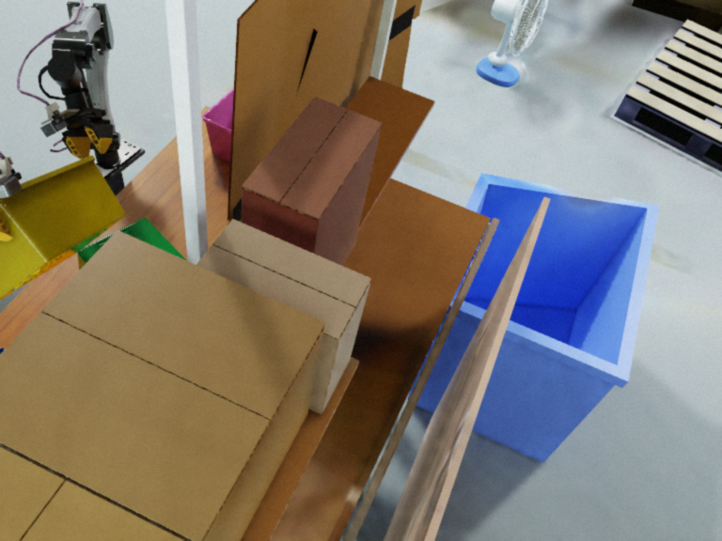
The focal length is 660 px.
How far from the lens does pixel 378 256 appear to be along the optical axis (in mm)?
1836

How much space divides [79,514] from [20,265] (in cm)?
71.8

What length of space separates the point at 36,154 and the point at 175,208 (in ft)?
5.48

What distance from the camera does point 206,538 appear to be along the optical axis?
0.68 m

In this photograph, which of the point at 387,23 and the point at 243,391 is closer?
the point at 243,391

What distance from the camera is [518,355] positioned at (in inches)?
83.71

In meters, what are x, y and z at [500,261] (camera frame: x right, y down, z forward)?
(0.578, -0.037, 2.747)

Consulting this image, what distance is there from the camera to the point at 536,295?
2.91 metres

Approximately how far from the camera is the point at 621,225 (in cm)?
255.7

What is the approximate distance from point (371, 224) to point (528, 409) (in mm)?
928

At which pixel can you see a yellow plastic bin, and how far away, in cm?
(57, 212), 128.9 cm

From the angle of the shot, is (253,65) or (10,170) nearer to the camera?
(253,65)

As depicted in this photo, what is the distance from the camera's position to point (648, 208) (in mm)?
2480

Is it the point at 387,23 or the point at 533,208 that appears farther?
the point at 533,208

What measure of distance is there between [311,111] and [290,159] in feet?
0.42

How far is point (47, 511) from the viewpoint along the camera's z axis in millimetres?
661

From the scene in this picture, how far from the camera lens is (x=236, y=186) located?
126.3 centimetres

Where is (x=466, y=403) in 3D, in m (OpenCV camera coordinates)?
(0.214, 0.269, 1.340)
